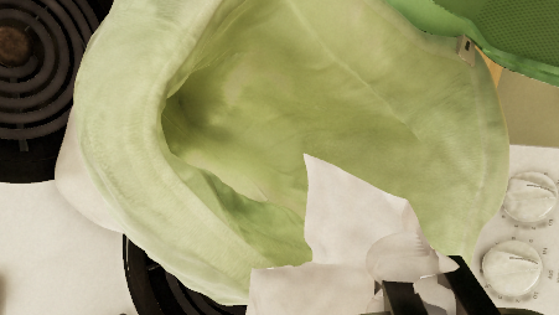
So how far away from us is the point at x=330, y=6 in this picture?
a) 406 mm b) 1592 mm c) 804 mm d) 3154 mm

a

How far is the point at x=429, y=305 from me, looking through this camera?
a) 149 mm b) 260 mm

a

Work out how far the stove knob at x=521, y=194 is from the camera's viewpoint.
a) 153 mm b) 591 mm c) 301 mm

b

i need the depth for the point at x=244, y=227
a) 262 mm b) 181 mm c) 380 mm

c

Now find how far the point at x=181, y=110 is from the stove knob at x=521, y=194.
a) 319 mm b) 493 mm

a

Under 300 mm from the camera, the point at x=45, y=306?
a) Yes b) No

b

Give me the range from the camera to the point at x=402, y=225.
a) 198 mm b) 120 mm c) 73 mm d) 44 mm

a

